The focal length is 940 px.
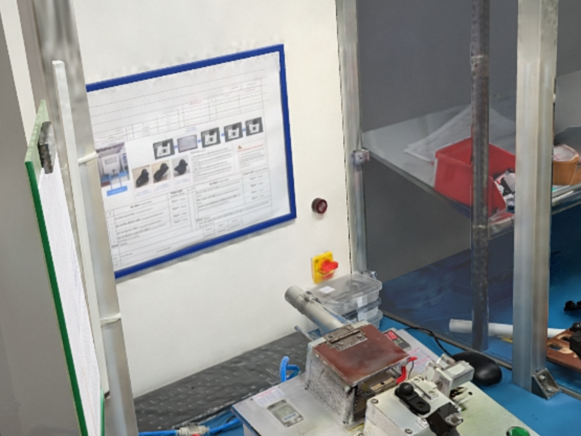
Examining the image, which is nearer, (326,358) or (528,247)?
(326,358)

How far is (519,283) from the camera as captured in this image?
1.579 metres

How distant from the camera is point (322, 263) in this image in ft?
6.102

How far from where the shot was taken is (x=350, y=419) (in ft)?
4.212

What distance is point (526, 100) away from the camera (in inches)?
57.84

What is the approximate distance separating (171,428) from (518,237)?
0.657 metres

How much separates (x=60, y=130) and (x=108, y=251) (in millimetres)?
150

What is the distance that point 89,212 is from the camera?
3.347ft

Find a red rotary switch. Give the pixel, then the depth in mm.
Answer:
[326, 264], 1860 mm

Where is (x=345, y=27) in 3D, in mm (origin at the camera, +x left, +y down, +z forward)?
(-103, -354, 1764)

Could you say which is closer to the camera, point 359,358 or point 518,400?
point 359,358

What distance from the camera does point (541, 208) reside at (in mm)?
1520

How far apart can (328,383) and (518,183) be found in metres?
0.480

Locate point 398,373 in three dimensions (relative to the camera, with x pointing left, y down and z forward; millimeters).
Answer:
(-152, 219, 1327)

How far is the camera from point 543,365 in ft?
5.347

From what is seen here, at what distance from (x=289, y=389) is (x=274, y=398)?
3.0cm

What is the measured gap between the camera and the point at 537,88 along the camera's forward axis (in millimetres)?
1446

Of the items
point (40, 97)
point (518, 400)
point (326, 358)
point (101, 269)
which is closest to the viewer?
point (40, 97)
